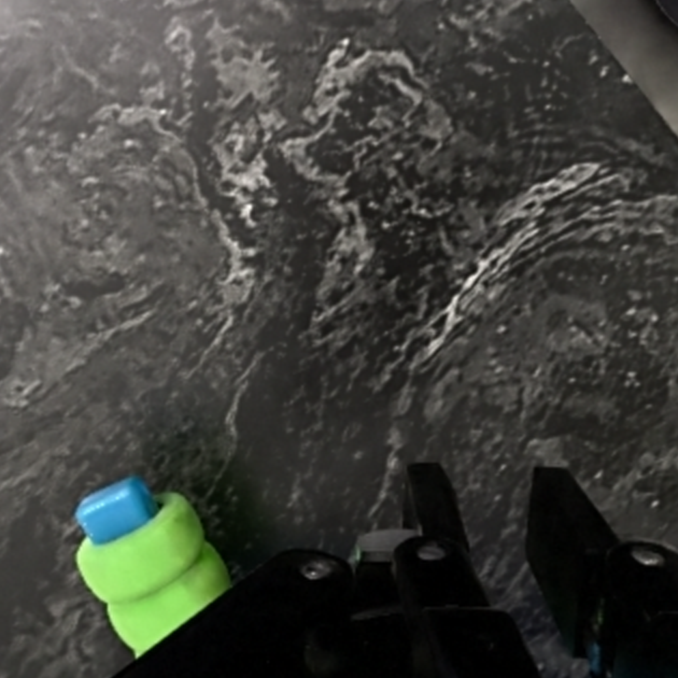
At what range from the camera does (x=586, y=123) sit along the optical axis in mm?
240

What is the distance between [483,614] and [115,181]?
185mm

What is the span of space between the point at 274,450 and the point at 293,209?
79 mm

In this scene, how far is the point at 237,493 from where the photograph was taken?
0.26 m

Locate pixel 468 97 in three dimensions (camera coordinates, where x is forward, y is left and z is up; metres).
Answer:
(0.237, -0.037, 0.070)

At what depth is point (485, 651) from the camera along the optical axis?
0.296 ft

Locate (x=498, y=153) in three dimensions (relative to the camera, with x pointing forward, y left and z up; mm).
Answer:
(241, -47, 54)

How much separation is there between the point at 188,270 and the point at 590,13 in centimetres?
23.8

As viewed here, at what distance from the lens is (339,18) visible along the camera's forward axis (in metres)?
0.23

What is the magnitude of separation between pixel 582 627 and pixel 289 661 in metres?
0.05

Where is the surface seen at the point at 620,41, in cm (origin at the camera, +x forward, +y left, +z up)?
(37.3, -12.7, 13.3)

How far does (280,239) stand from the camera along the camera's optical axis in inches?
9.61

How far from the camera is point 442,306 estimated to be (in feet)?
0.82

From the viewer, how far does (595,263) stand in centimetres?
24.8

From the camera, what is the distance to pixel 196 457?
0.26m

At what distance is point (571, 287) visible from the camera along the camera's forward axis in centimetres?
25.0
